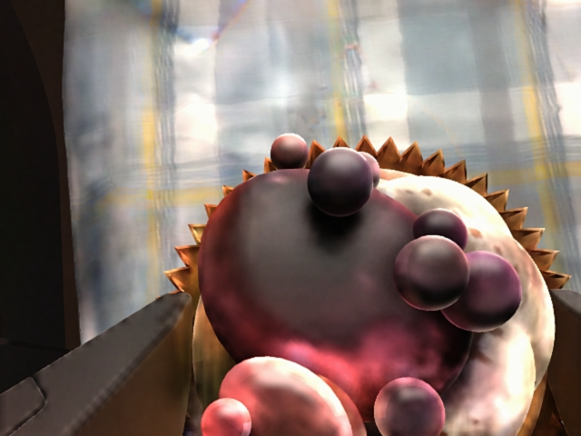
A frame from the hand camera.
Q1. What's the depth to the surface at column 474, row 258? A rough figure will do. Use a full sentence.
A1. The scene depth at the surface at column 474, row 258 is 7 centimeters.

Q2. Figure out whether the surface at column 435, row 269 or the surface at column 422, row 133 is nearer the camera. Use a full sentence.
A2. The nearer to the camera, of the surface at column 422, row 133 and the surface at column 435, row 269, is the surface at column 435, row 269.

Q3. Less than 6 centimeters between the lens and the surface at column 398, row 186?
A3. No.

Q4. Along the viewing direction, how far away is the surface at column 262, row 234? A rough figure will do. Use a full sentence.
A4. From the viewpoint of this photo, the surface at column 262, row 234 is 8 centimeters away.

